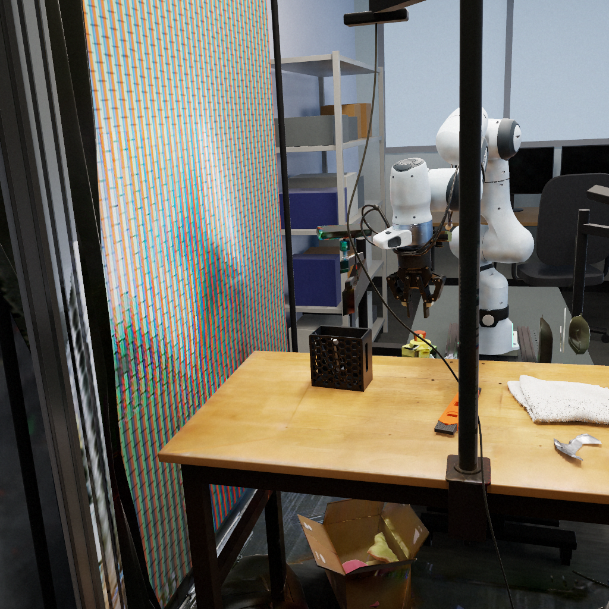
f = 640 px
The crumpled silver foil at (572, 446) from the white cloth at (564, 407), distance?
16 cm.

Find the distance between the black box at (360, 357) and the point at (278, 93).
151 cm.

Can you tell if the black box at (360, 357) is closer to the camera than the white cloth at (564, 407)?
Nope.

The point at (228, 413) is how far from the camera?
145 cm.

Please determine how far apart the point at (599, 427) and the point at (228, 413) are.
79 cm.

